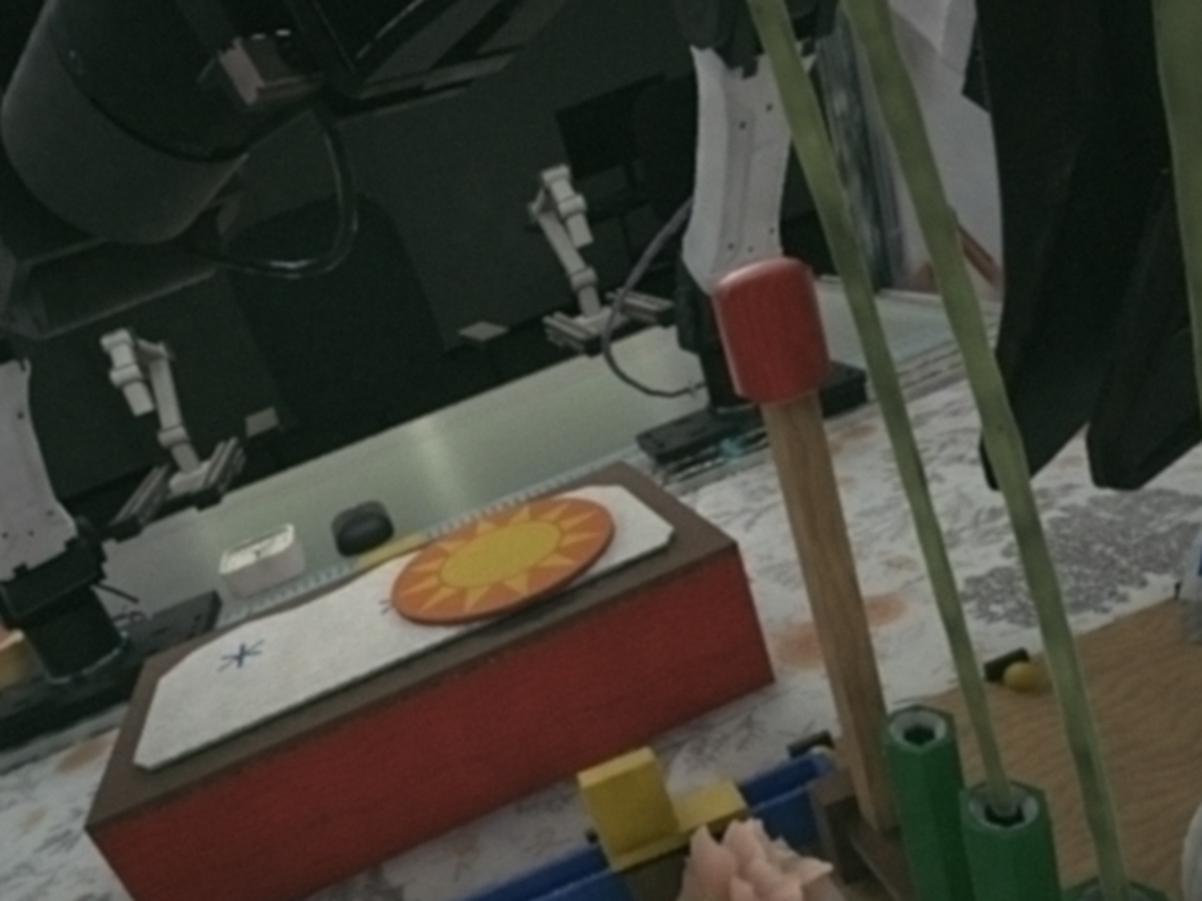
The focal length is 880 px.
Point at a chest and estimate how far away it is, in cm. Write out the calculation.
Location: (458, 739)
Edge pixels: (91, 839), (738, 541)
Apparent span = sqrt((738 - 91)^2 + (839 - 541)^2) = 712 px
Actual span: about 33.0 cm
Depth = focal length * actual span / apparent span = 880 * 33.0 / 712 = 40.8 cm
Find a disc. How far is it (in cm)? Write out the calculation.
Location: (533, 551)
Edge pixels: (394, 606), (612, 518)
Apparent span = sqrt((612 - 394)^2 + (606 - 518)^2) = 235 px
Actual span: about 12.7 cm
Depth = focal length * actual span / apparent span = 880 * 12.7 / 235 = 47.6 cm
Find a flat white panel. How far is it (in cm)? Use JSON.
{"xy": [317, 654], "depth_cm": 46.1}
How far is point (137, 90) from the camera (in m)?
0.206
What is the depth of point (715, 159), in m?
0.592
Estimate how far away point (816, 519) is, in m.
0.251
